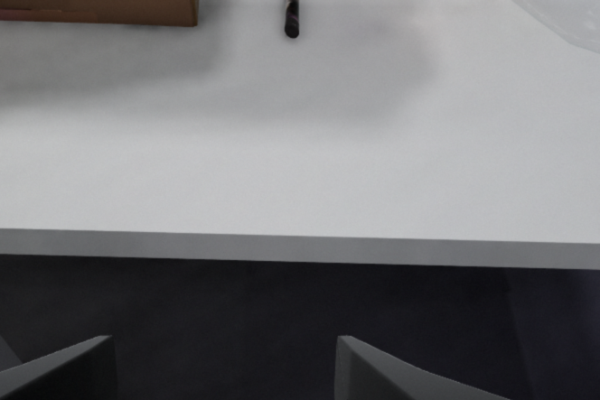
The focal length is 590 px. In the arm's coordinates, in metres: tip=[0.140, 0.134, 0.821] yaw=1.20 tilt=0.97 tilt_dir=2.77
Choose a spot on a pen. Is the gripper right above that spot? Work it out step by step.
Pen: pixel (290, 32)
Where the gripper would land: below the image
Offset right in the image ~ 0.030 m
Offset up in the image ~ 0.292 m
Image right, in the arm's axes = (cos(yaw), sin(yaw)) = (cos(1.20), sin(1.20)) = (0.362, 0.932)
Image up, in the arm's axes = (-sin(yaw), cos(yaw)) = (-0.932, 0.362)
Move = offset right * image right + offset up * image up = 0.030 * (0.362, 0.932) + 0.292 * (-0.932, 0.362) = (-0.261, 0.134) m
New position = tip + move = (0.140, 0.134) + (-0.261, 0.134) = (-0.121, 0.268) m
Distance to move = sqrt((-0.261)**2 + 0.134**2) = 0.293 m
Lined up (within 0.02 m)? 0.293 >= 0.02, so no
